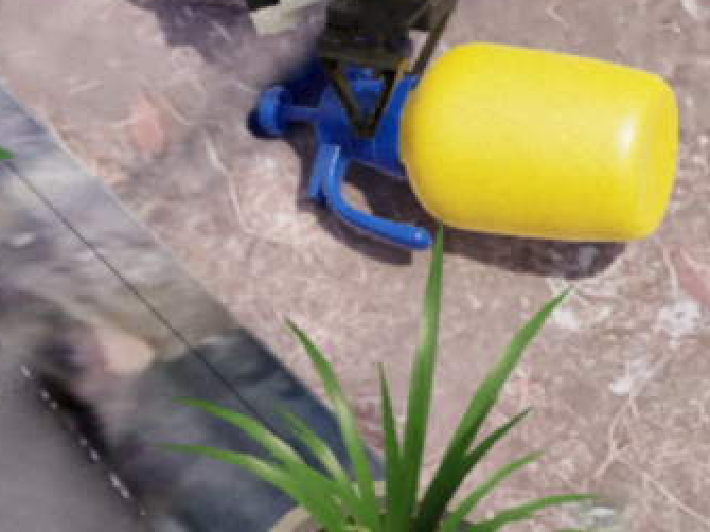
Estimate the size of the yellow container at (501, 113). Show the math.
Physical span ≈ 20.2 cm
Edges: (400, 126), (675, 162)
Apparent span = √((675 − 400)² + (162 − 126)²) = 277 px
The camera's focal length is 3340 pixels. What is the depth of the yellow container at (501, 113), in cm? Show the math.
Distance = focal length × physical span ÷ apparent span = 3340 × 20.2 ÷ 277 = 243.6 cm
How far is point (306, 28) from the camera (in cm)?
257.7
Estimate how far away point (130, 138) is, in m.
2.515
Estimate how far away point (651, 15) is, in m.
2.576
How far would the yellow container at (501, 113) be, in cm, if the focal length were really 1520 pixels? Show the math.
Distance = focal length × physical span ÷ apparent span = 1520 × 20.2 ÷ 277 = 110.8 cm
